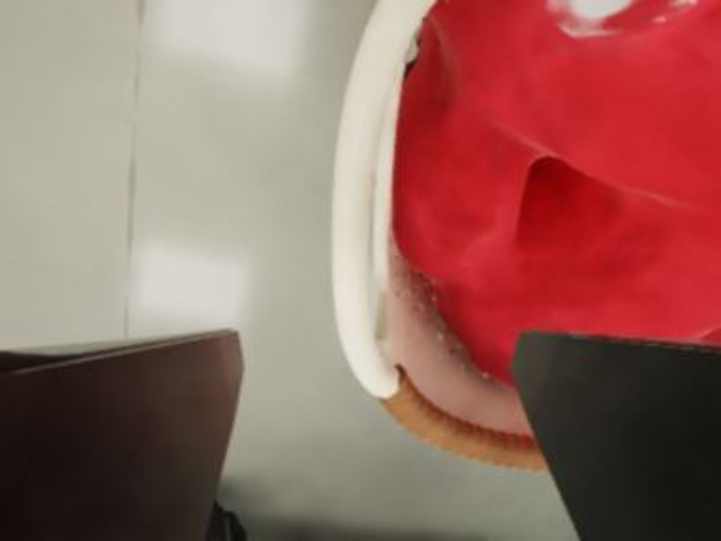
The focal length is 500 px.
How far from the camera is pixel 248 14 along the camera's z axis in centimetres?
24.8

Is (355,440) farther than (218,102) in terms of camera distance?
Yes

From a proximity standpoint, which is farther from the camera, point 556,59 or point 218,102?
point 218,102

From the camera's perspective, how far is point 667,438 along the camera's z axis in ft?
0.205

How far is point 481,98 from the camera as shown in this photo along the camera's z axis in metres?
0.185

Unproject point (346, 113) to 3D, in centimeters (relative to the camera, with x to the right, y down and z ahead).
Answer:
(-0.4, -3.8, 12.2)

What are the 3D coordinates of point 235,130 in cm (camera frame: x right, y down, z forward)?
(-7.0, -7.8, 27.7)

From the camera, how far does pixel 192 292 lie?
1.086 feet

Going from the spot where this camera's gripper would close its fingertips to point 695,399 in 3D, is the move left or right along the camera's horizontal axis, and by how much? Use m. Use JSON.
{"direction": "right", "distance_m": 0.033}

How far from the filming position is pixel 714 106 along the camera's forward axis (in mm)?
134

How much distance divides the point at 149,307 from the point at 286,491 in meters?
0.222

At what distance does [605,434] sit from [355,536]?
48.3 cm

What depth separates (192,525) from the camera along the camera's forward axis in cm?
7.3

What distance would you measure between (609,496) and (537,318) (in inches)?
5.24

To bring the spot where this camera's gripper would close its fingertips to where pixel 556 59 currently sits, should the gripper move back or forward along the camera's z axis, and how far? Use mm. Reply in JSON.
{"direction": "forward", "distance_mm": 45}

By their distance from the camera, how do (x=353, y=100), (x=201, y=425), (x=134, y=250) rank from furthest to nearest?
(x=134, y=250), (x=353, y=100), (x=201, y=425)

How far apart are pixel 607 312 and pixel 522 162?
0.067 metres

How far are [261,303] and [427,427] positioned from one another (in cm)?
18.0

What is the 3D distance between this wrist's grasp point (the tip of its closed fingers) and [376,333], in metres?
0.071

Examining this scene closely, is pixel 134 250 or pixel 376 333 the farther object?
pixel 134 250

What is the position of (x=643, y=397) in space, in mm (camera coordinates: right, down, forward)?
(36, 16, 67)

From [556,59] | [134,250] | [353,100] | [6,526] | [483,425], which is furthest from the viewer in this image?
[134,250]

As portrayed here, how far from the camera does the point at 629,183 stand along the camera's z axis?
158 mm

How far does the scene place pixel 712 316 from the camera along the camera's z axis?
0.594 feet

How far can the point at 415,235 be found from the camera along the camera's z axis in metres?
0.216

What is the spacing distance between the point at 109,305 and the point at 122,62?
0.160m

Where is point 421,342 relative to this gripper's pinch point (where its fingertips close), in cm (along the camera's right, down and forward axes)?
(2.3, 1.6, 11.8)
